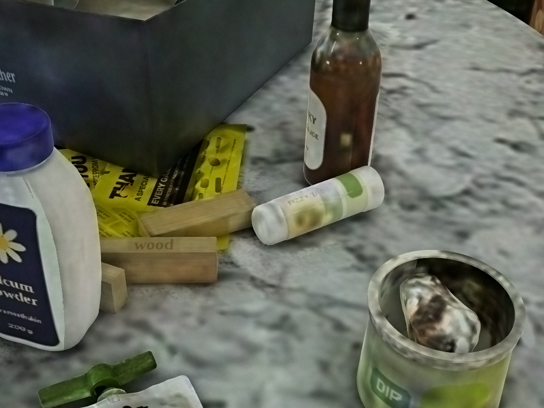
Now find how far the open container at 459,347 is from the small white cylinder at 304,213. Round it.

I get 0.16 m.

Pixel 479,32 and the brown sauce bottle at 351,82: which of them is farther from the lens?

Pixel 479,32 is the more distant one.

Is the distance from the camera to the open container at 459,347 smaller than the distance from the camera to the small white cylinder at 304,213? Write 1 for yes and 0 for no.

1

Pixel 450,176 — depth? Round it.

Roughly 0.61 m from the viewpoint.

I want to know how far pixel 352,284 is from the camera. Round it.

Pixel 352,284 sits about 0.51 m away.

